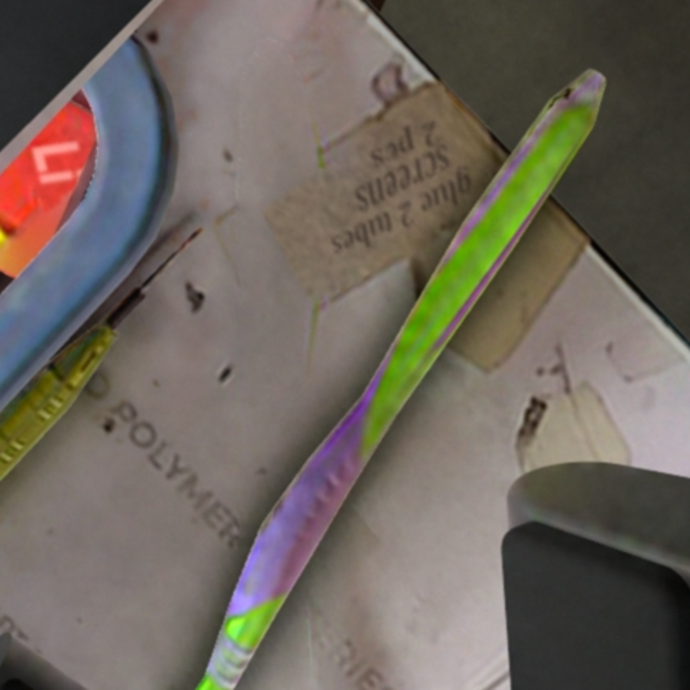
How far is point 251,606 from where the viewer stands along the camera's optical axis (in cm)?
20.0

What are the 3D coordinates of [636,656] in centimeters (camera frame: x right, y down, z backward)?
(2.6, 2.8, -9.8)

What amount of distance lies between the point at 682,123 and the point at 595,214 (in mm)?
62

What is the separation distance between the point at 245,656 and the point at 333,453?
0.04 metres

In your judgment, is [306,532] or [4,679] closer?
[4,679]

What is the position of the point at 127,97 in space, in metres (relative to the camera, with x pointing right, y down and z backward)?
(-0.028, -0.032, -0.141)

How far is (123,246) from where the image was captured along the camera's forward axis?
14.3 cm

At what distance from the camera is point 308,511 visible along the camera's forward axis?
19.7cm

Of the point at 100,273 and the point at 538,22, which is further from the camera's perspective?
the point at 538,22

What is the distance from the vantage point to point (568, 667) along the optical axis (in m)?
0.11

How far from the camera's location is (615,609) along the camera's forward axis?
9.9cm

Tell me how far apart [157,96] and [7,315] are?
3.5 cm

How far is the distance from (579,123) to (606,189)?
1.308 feet

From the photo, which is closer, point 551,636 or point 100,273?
point 551,636

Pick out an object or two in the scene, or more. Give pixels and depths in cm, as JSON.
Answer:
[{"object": "toothbrush", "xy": [280, 528], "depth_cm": 19.8}]

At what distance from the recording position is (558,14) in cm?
57.7

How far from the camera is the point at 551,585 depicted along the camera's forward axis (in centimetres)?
10.5

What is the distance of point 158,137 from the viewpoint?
14.2 centimetres
